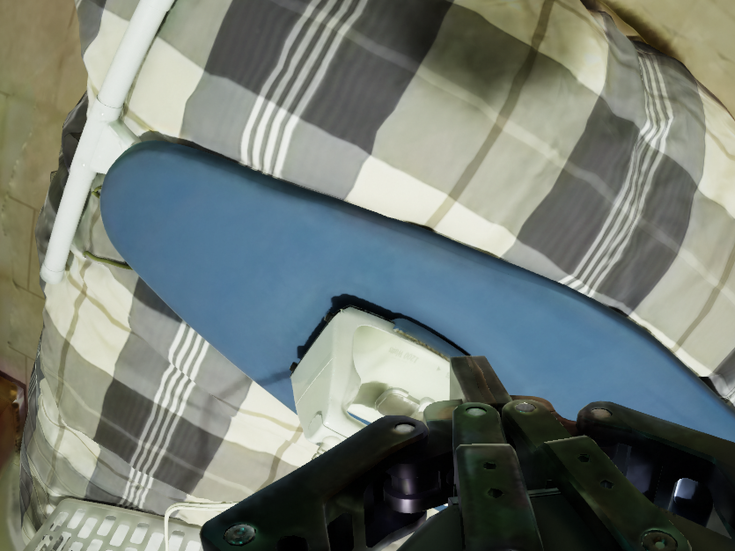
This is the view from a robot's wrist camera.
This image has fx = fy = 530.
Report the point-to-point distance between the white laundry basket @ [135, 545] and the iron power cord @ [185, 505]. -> 443mm
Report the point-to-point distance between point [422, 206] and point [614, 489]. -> 375mm
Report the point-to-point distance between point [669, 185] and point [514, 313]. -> 199mm
